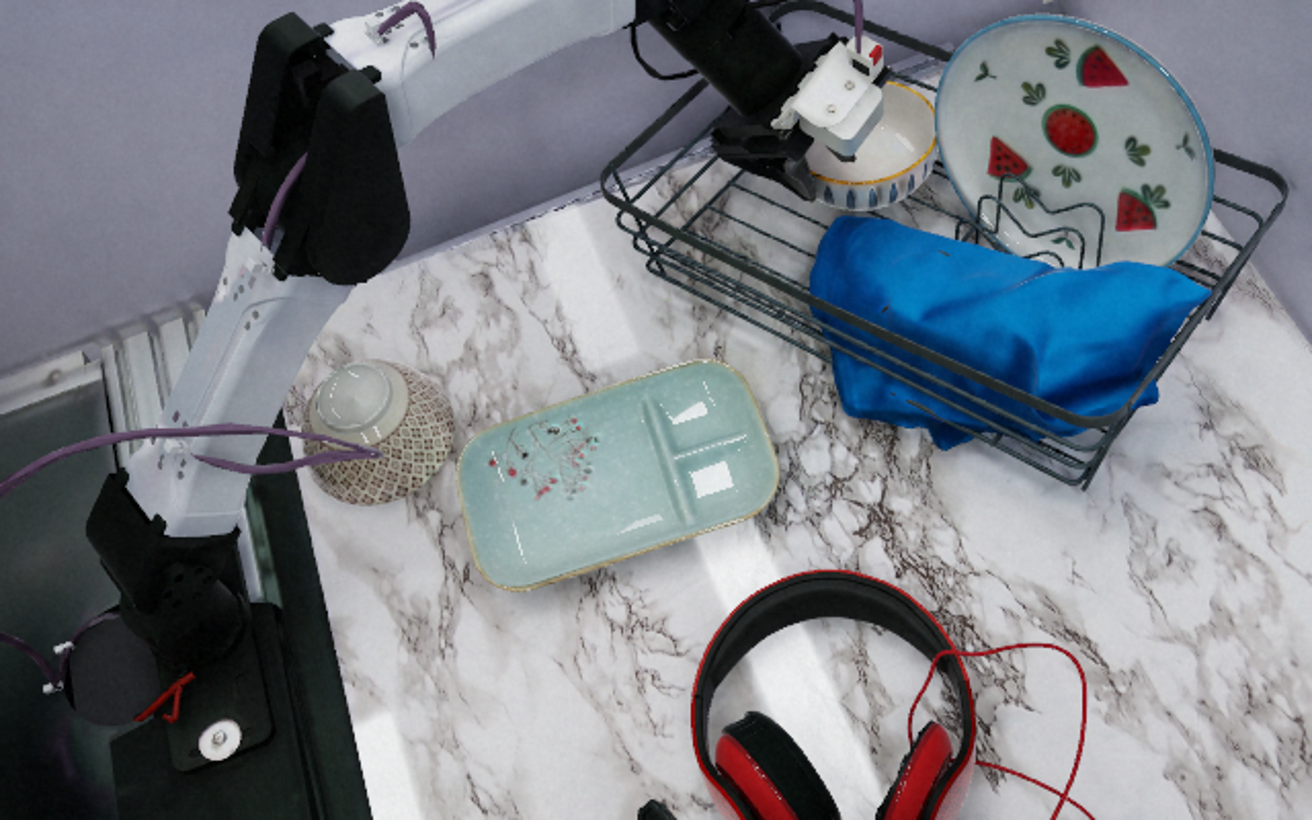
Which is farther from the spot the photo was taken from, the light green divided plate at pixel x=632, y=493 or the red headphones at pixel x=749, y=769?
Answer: The light green divided plate
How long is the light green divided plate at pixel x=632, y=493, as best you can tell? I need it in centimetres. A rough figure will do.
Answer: 22 centimetres
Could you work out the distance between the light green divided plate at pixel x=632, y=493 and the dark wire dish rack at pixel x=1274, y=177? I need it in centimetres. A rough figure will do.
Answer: 48 centimetres
